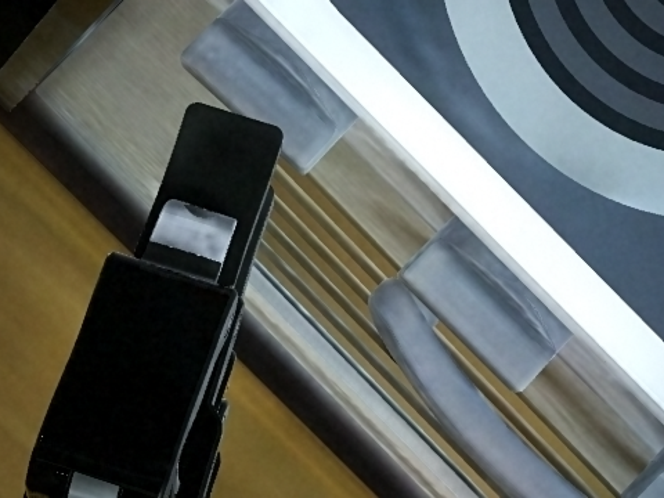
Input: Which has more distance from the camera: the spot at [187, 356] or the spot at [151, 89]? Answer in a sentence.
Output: The spot at [151, 89] is further.
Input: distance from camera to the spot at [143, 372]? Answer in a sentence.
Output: The spot at [143, 372] sits about 59.5cm away.
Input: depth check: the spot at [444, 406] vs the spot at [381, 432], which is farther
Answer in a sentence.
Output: It's the spot at [381, 432].
